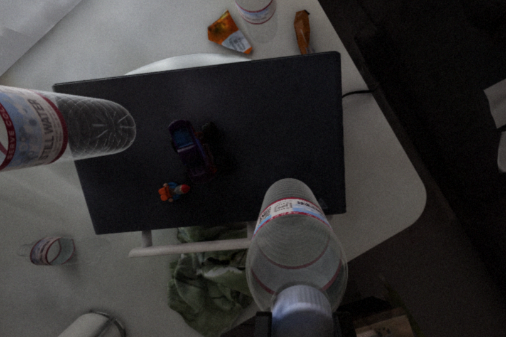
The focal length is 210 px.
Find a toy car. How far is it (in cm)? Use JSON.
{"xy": [190, 142], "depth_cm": 22.2}
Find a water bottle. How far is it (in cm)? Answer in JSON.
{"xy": [263, 19], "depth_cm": 33.0}
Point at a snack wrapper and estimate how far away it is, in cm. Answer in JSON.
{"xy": [225, 29], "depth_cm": 40.9}
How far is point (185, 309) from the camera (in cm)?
54.4
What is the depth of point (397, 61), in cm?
86.3
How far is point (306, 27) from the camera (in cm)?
40.0
